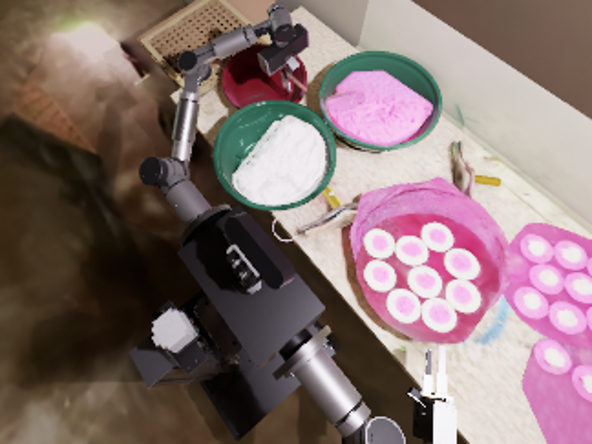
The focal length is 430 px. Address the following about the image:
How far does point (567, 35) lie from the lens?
1.05 metres

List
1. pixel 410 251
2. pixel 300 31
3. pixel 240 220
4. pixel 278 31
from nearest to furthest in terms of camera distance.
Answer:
pixel 240 220 → pixel 278 31 → pixel 300 31 → pixel 410 251

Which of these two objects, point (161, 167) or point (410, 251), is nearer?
point (161, 167)

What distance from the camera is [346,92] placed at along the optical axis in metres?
1.46

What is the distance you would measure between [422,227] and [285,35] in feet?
2.21

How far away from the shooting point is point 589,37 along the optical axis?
3.347 feet

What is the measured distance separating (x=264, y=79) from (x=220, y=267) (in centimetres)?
88.3

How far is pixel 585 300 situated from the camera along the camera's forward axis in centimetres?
138.3

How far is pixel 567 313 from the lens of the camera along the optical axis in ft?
4.51

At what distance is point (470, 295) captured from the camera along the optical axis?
129.1cm

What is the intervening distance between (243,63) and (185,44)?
281 mm

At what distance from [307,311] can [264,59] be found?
699mm

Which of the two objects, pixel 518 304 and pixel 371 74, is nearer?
pixel 518 304

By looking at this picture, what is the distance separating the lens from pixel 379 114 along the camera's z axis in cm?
143.2

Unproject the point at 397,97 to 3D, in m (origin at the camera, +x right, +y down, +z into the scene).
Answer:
(0.320, -0.423, 1.450)

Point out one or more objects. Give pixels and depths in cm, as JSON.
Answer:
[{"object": "dark pink sheet", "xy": [408, 258], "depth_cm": 131.0}]

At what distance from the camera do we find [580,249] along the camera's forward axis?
142.7cm

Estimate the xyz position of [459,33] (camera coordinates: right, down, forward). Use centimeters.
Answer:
(45.7, -55.2, 125.7)
